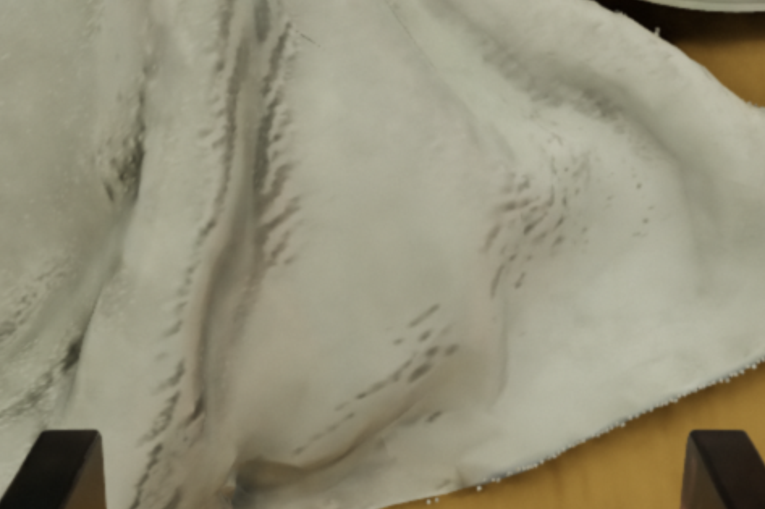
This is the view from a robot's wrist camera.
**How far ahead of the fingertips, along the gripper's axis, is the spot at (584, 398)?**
0.151 m

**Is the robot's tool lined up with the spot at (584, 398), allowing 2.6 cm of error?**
nope

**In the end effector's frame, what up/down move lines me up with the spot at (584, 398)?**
down by 0.042 m

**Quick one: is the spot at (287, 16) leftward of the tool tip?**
yep

